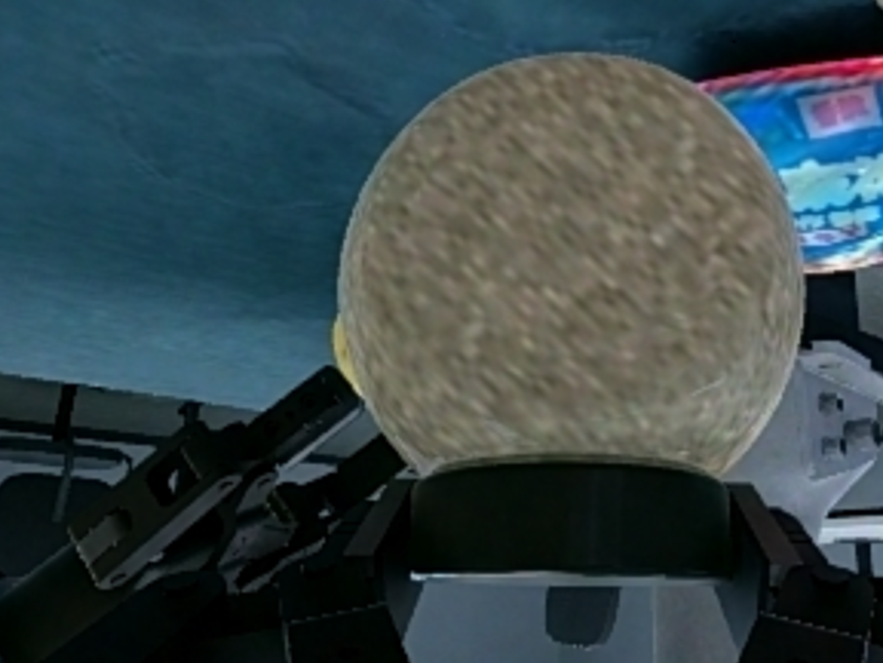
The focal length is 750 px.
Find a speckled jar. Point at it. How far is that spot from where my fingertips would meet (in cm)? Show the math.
Where the fingertips would meet: pixel (569, 529), depth ~ 15.3 cm
Speckled jar: pixel (642, 216), depth ~ 12.6 cm
Forward = object depth - fingertip depth = 12.6 - 15.3 = -2.7 cm
Right of the fingertips ~ 1.1 cm
Down from the fingertips ~ -5.8 cm
Distance = sqrt(forward**2 + right**2 + down**2) = sqrt((-2.7)**2 + 1.1**2 + (-5.8)**2) = 6.5 cm
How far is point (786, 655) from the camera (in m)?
0.082
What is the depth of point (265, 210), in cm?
36.7
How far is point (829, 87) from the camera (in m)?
0.235
